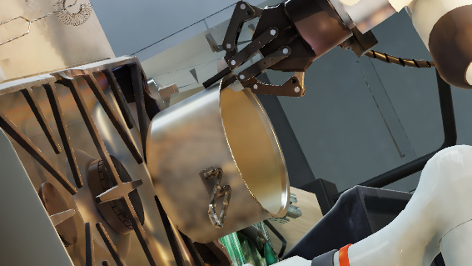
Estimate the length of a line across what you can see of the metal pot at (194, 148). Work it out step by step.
True size ≈ 15.9 cm
Opposite edges: (192, 96), (239, 230)
Size in the image = √((239 − 192)² + (230 − 96)²) = 142 px
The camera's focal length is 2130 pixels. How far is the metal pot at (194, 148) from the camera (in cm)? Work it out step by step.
Depth = focal length × true size / size in the image = 2130 × 15.9 / 142 = 238.5 cm
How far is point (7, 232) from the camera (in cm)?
203.7
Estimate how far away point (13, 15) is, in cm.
238.7
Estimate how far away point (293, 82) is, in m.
2.385
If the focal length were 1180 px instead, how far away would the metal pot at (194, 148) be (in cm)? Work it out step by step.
Depth = focal length × true size / size in the image = 1180 × 15.9 / 142 = 132.1 cm
